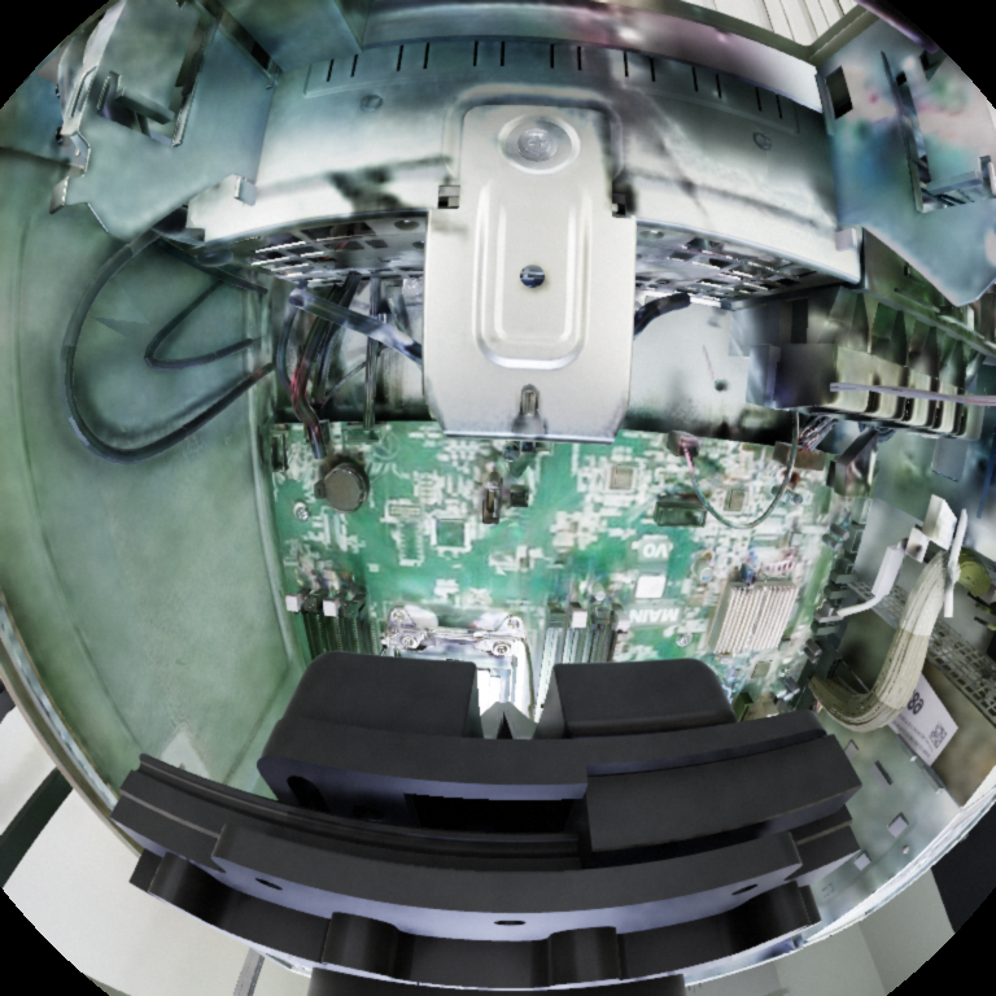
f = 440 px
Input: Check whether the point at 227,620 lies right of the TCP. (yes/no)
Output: No.
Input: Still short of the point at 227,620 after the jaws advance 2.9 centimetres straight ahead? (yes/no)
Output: No.
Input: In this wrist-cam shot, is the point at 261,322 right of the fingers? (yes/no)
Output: No.
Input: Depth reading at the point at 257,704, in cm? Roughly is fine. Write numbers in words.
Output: Seventeen centimetres.
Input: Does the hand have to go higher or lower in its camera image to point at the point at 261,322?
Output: Up.
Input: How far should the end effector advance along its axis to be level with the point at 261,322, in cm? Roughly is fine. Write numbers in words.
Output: Eight centimetres.
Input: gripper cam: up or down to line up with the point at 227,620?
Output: Up.
